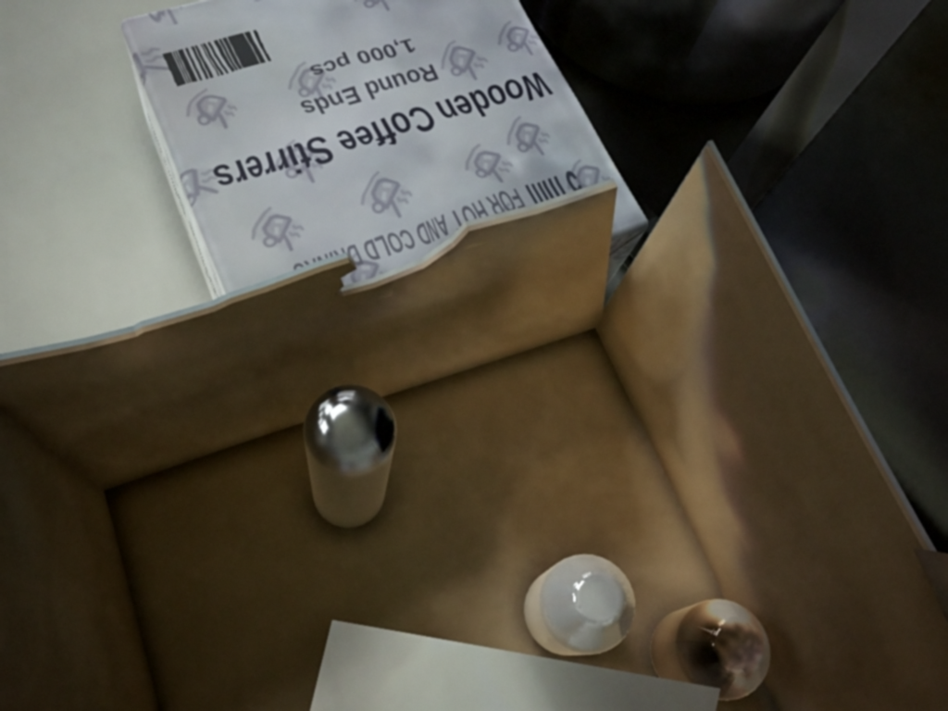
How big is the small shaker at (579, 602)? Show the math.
Actual size ≈ 3.1 cm
Edge pixels: (579, 554), (579, 655)
Size in pixels = 655 - 554 = 101 px
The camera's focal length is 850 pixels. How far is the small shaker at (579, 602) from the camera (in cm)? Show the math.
Distance from the camera = focal length × actual size / size in pixels = 850 × 3.1 / 101 = 26.1 cm
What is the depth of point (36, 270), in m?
0.333
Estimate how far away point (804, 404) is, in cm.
23.8
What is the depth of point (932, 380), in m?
0.263
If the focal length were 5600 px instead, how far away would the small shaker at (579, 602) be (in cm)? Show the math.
Distance from the camera = focal length × actual size / size in pixels = 5600 × 3.1 / 101 = 171.9 cm
